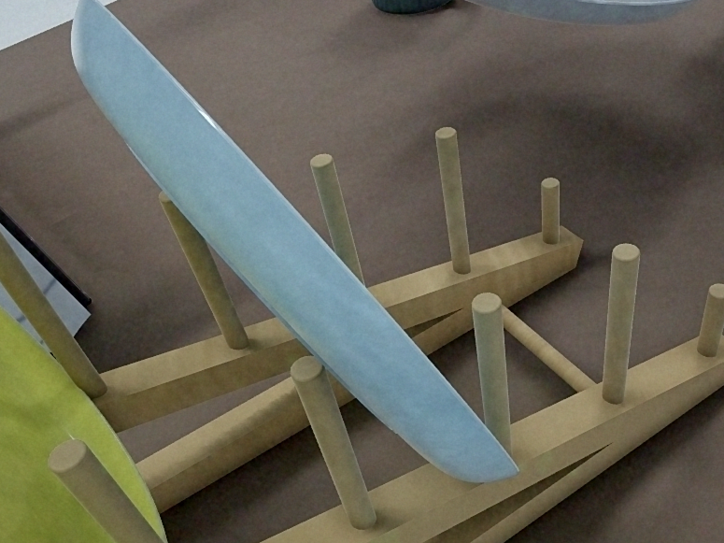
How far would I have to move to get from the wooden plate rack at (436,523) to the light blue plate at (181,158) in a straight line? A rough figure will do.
About 16 cm.
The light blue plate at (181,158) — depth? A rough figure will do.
About 15 cm.
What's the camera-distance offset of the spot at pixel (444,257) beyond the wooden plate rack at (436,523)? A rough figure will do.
About 17 cm.
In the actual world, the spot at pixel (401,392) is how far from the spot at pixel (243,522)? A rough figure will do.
About 18 cm.
